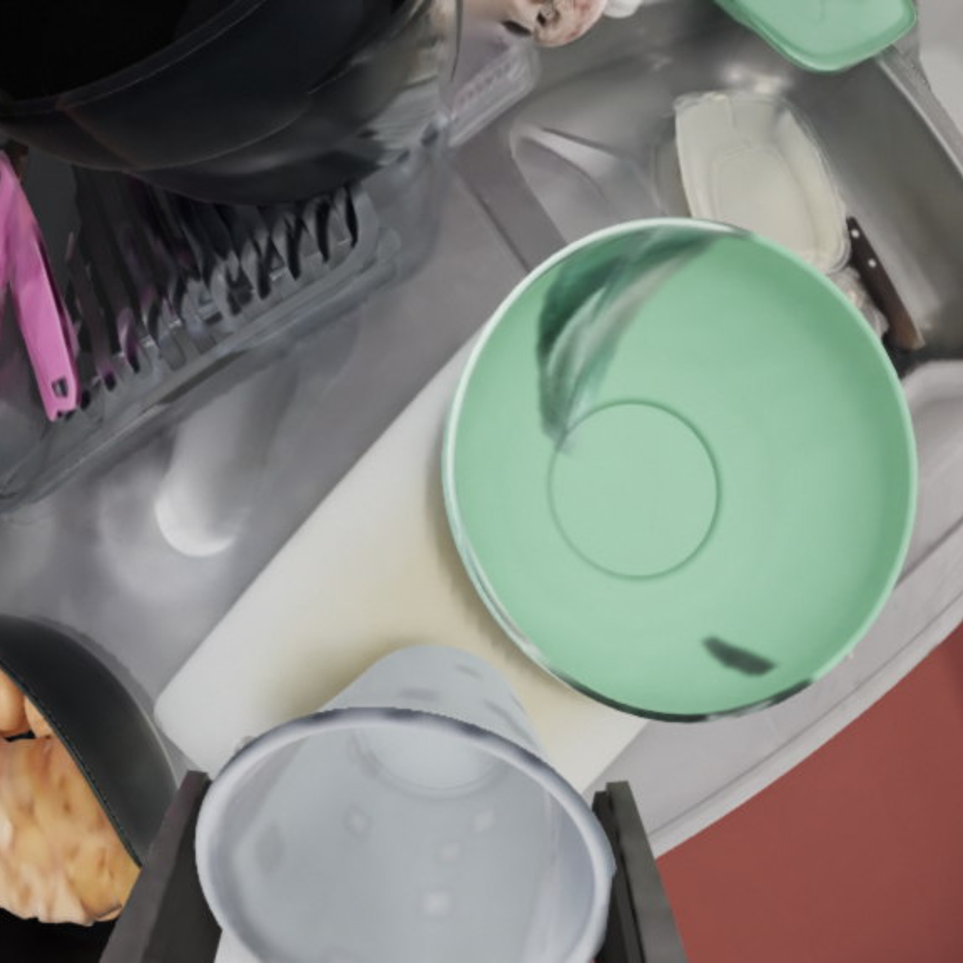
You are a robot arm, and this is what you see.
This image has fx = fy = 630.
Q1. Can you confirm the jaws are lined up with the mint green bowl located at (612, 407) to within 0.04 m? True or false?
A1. false

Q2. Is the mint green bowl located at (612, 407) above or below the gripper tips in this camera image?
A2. above

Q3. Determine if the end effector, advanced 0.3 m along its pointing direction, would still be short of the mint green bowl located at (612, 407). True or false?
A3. false

